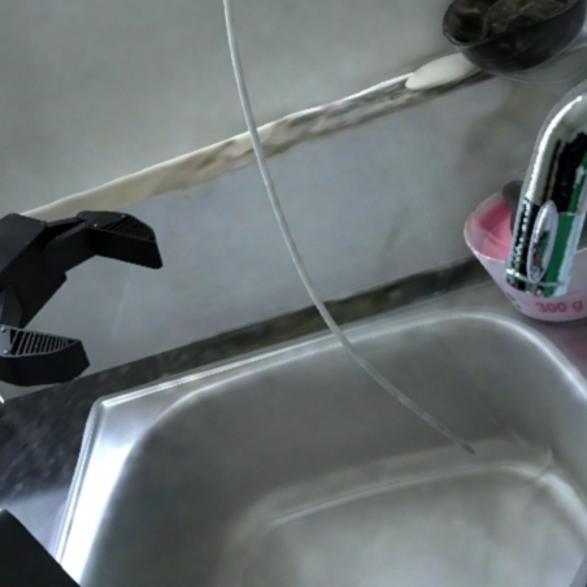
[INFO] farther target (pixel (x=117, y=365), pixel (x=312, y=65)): Pixel (x=117, y=365)
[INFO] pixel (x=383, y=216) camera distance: 27.2 inches
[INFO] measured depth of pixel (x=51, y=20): 25.0 inches
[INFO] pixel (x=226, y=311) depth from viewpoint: 29.6 inches
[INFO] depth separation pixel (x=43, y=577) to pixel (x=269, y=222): 21.8 inches
